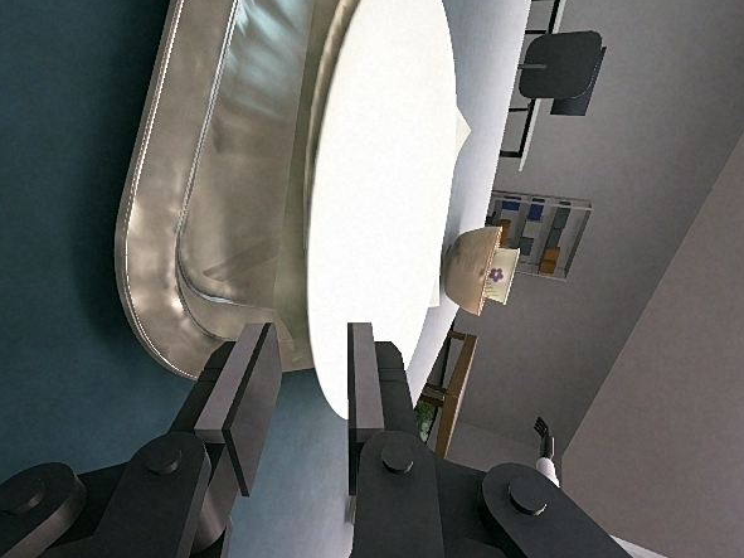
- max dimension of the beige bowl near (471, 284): 98 millimetres
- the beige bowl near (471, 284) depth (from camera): 428 millimetres
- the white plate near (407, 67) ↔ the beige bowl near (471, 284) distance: 298 millimetres
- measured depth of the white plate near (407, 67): 166 millimetres
